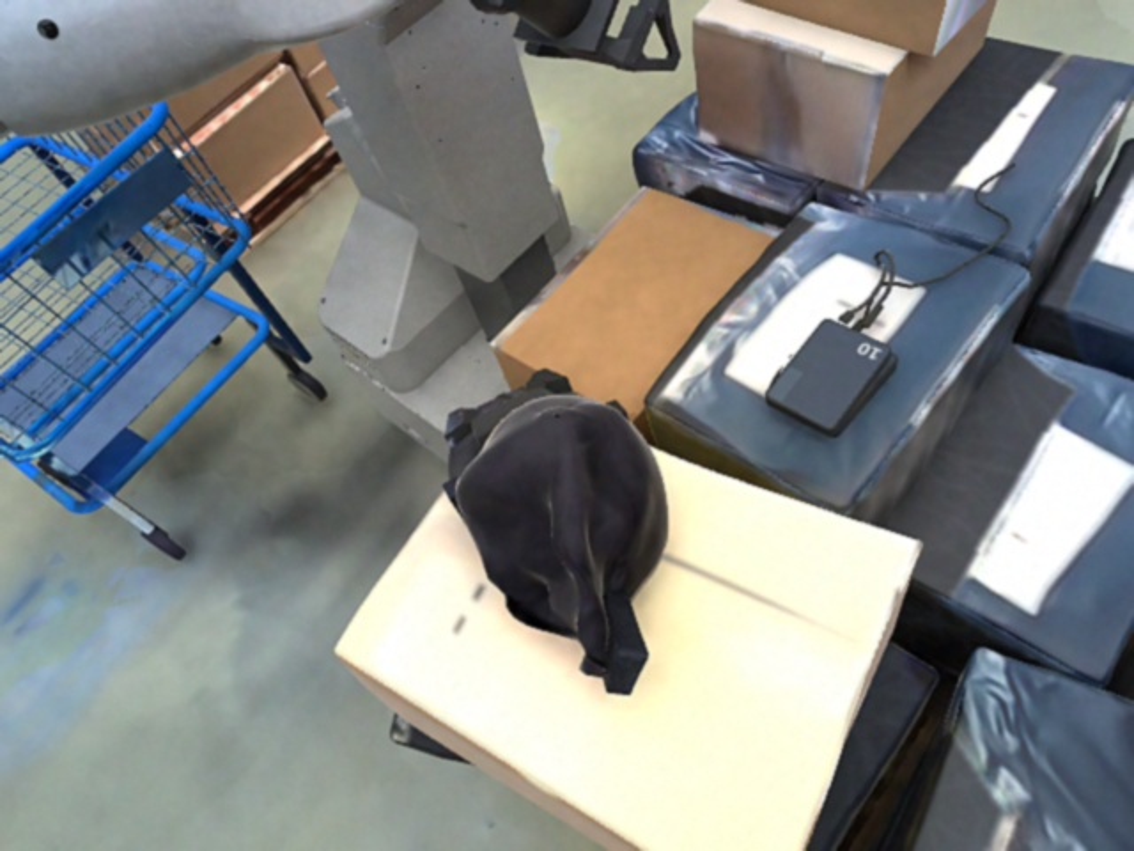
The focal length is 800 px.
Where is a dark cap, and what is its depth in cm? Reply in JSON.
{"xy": [582, 515], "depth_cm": 54.6}
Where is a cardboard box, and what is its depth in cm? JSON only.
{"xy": [826, 77], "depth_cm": 83.5}
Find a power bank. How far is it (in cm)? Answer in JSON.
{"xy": [801, 394], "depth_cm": 73.7}
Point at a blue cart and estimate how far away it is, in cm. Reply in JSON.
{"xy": [80, 447], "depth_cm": 150.5}
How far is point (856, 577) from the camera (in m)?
0.624
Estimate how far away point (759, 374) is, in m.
0.792
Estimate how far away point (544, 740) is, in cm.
60.5
